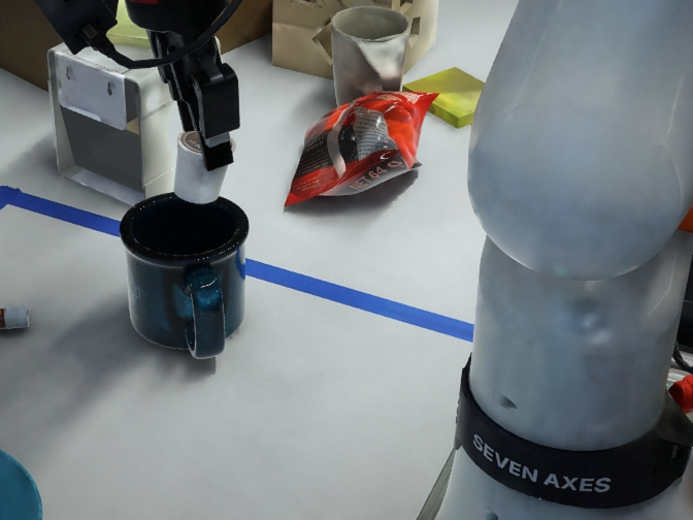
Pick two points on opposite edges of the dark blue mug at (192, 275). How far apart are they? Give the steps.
True size ≈ 9.5 cm
Opposite edges: (127, 272), (245, 278)
Size in the image = √((245 - 127)² + (278 - 272)²) = 118 px
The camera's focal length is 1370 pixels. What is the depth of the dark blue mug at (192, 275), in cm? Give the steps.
Depth = focal length · true size / size in the image = 1370 · 9.5 / 118 = 110.3 cm
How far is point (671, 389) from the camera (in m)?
0.804
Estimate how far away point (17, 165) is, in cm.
135.6
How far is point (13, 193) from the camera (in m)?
1.312
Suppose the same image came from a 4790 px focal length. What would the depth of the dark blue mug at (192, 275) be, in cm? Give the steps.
Depth = focal length · true size / size in the image = 4790 · 9.5 / 118 = 385.6 cm
